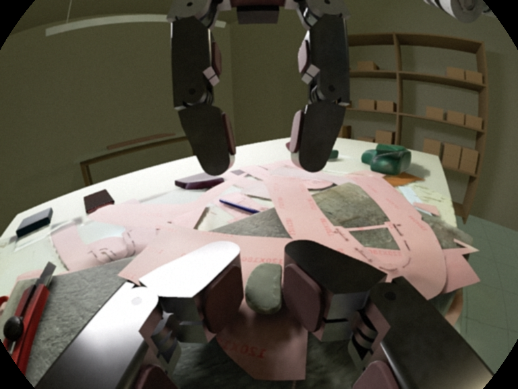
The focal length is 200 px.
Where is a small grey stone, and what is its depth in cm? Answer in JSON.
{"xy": [264, 301], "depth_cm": 10.3}
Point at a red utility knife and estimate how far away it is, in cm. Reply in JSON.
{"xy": [45, 283], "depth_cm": 9.7}
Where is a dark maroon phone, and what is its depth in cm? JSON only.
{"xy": [93, 202], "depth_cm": 39.1}
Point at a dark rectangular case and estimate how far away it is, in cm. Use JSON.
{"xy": [39, 219], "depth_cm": 27.8}
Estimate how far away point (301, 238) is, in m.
0.176
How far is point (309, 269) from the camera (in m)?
0.084
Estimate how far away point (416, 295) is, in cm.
5.5
